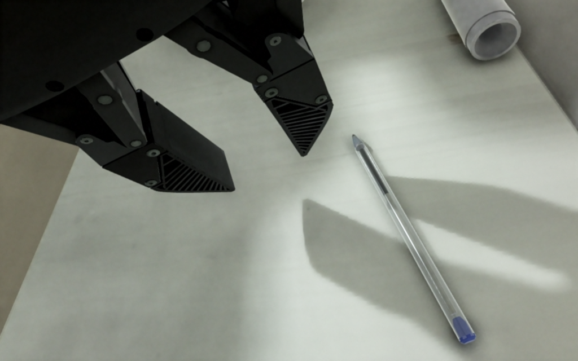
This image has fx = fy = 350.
Which has the larger depth value, the point at <503, 179> or the clear pen at <442, 292>? Answer: point at <503, 179>
Which has the larger depth value, the point at <290, 65> or the point at <217, 269>? Answer: point at <217, 269>
Which has the larger depth value, the point at <356, 212> or the point at <335, 136>? Answer: point at <335, 136>
Which has the larger depth value, the point at <1, 49> or the point at <15, 122>? Answer: point at <15, 122>
What's the 3D distance the point at <15, 122> to the clear pen at <442, 292>? Measure in millimeters. Answer: 187
